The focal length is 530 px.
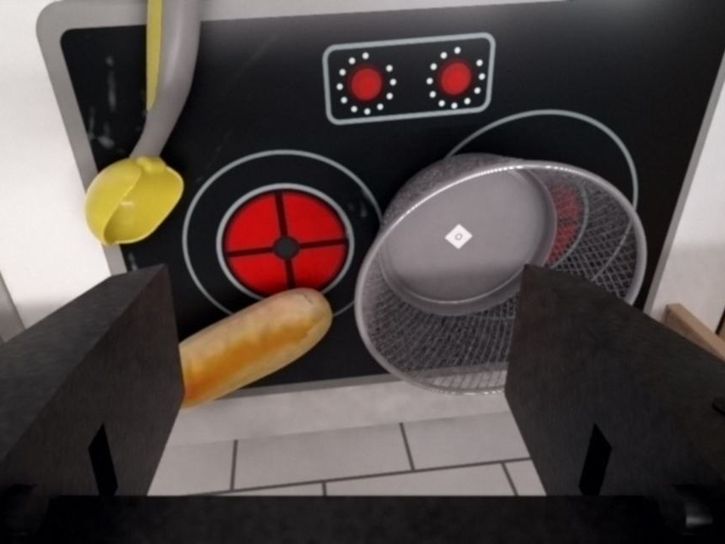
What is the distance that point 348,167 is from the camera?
0.819ft

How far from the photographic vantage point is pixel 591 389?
6.3 cm

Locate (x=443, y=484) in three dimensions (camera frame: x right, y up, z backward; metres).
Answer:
(0.046, -0.122, -0.309)

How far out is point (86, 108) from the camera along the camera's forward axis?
21.9 cm

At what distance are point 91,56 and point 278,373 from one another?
0.615 feet

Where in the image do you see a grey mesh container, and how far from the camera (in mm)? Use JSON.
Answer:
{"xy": [467, 211], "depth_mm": 268}

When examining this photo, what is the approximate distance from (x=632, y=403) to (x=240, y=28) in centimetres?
20.8

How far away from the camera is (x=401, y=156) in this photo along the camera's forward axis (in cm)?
25.1

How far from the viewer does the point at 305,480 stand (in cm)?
31.1

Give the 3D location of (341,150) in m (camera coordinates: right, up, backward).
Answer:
(-0.010, 0.056, -0.245)

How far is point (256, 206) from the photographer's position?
253 mm

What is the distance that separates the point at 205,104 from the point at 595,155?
186 mm

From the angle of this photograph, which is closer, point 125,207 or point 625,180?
point 125,207

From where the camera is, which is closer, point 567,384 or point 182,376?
point 567,384

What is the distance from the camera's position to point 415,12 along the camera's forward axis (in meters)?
0.22

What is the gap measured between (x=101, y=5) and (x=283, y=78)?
7.5 cm

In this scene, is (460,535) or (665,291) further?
(665,291)

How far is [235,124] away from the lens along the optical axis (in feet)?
0.76
